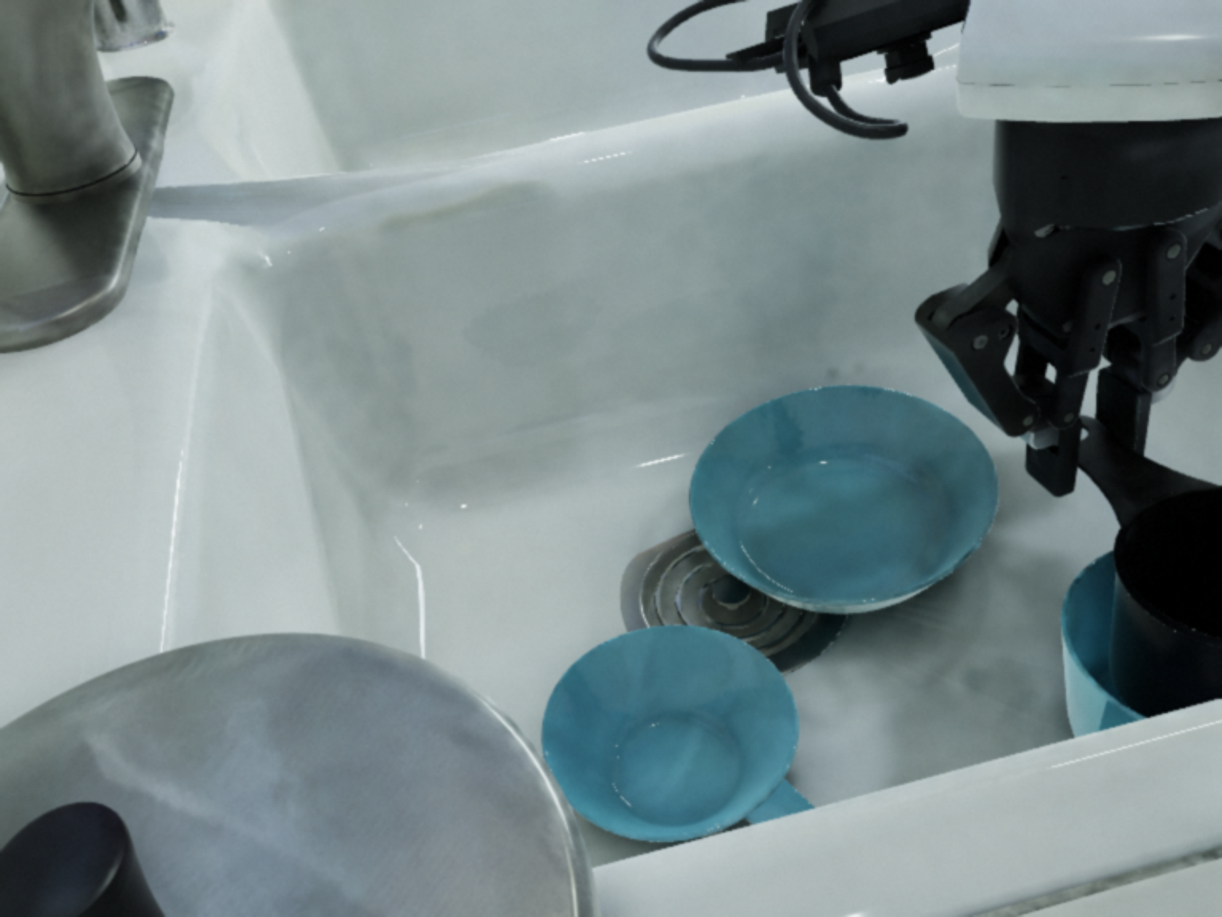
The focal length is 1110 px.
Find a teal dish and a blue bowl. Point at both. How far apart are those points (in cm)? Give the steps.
Teal dish: at (853, 494), depth ≈ 55.8 cm
Blue bowl: at (624, 757), depth ≈ 46.0 cm
Offset across the image ≈ 15.8 cm
Depth offset = 55.8 - 46.0 = 9.8 cm
Straight-line distance = √(offset across the image² + depth offset²) = √(15.8² + 9.8²) = 18.6 cm
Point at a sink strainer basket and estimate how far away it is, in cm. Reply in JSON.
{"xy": [731, 588], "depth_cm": 52.7}
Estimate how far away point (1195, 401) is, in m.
0.50
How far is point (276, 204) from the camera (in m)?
0.52
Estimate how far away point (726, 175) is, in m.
0.54
